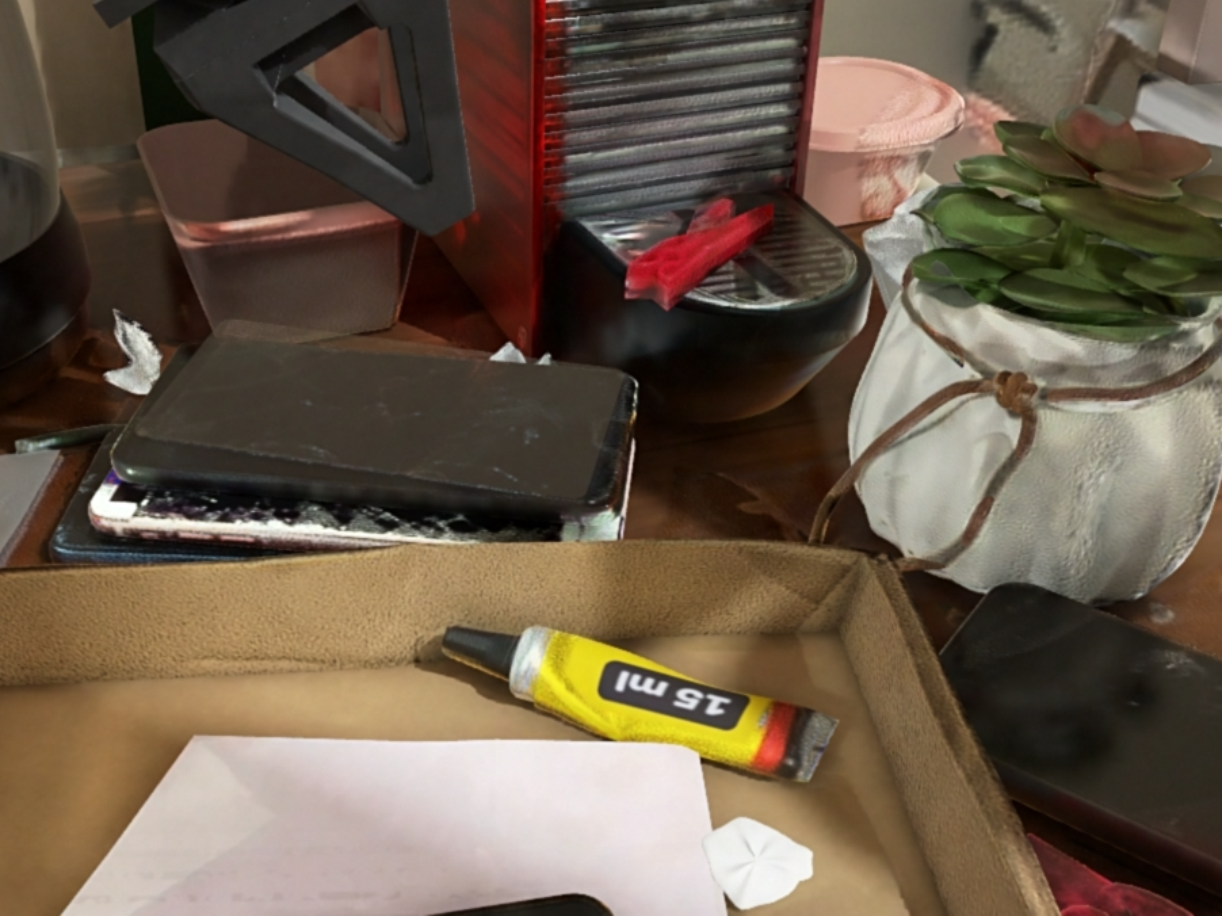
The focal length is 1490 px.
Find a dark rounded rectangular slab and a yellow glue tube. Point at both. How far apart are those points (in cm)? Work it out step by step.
Dark rounded rectangular slab: at (519, 403), depth: about 47.0 cm
Yellow glue tube: at (608, 706), depth: about 36.8 cm
Difference across the image: about 7.8 cm
Depth difference = 47.0 - 36.8 = 10.2 cm
Total distance = sqrt(difference across the image^2 + depth difference^2) = sqrt(7.8^2 + 10.2^2) = 12.8 cm
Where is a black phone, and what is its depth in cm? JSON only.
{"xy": [151, 453], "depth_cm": 44.5}
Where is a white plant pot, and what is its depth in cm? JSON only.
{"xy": [991, 389], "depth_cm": 40.6}
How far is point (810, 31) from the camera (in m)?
0.517
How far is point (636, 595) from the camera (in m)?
0.396
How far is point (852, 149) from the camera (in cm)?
61.2
